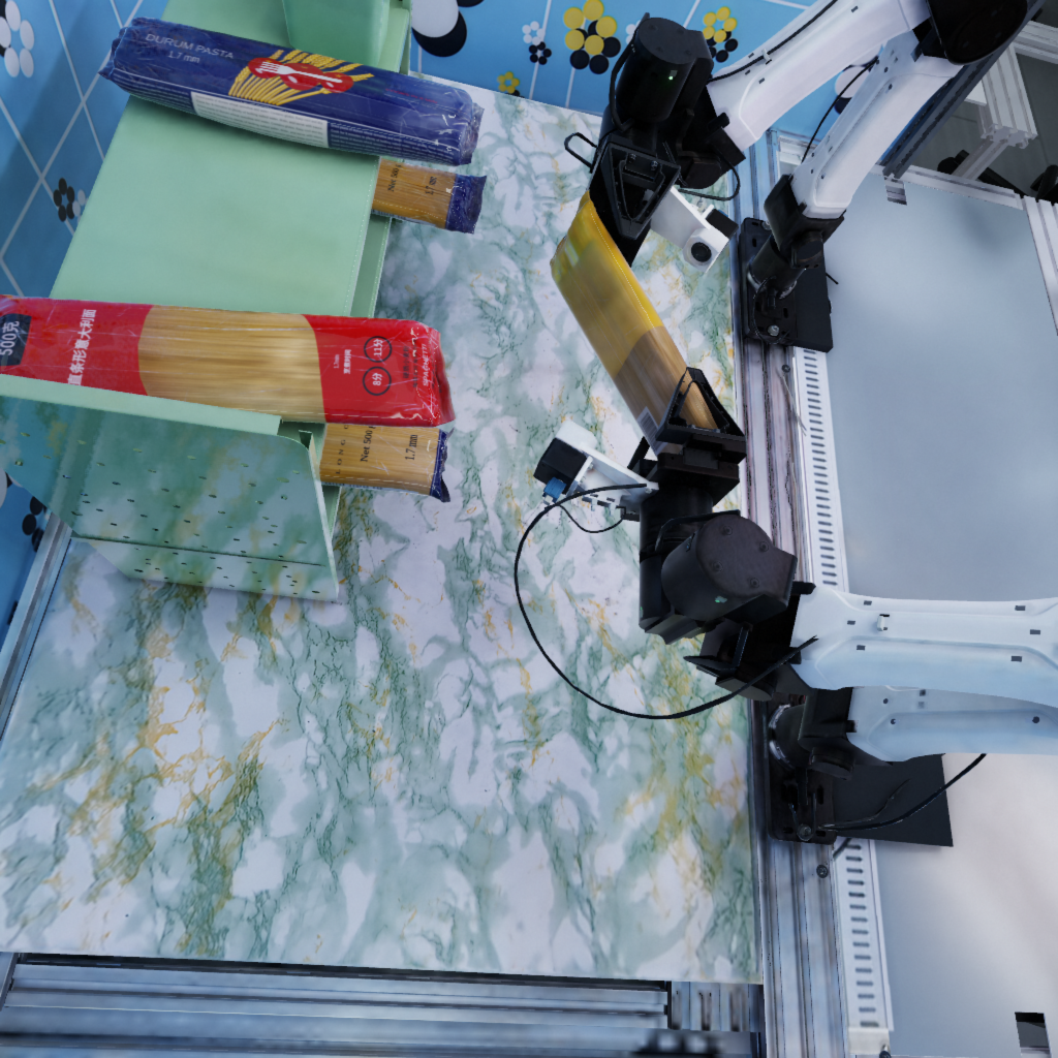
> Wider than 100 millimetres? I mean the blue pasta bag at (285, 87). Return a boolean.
False
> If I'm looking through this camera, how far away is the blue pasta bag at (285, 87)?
536 millimetres.
